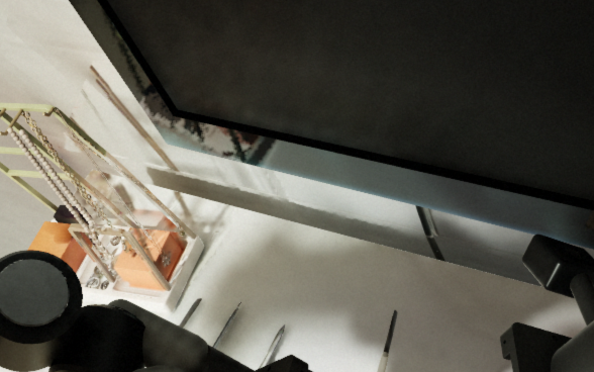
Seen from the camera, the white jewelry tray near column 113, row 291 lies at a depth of 1.03 metres.
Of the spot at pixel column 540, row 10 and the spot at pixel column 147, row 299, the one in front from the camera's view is the spot at pixel column 540, row 10.
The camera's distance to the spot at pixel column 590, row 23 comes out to 0.59 metres.
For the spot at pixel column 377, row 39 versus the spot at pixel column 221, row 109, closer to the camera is the spot at pixel column 377, row 39.
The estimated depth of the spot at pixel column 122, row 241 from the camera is 0.98 metres.
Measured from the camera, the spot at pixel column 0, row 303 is 0.61 metres away.
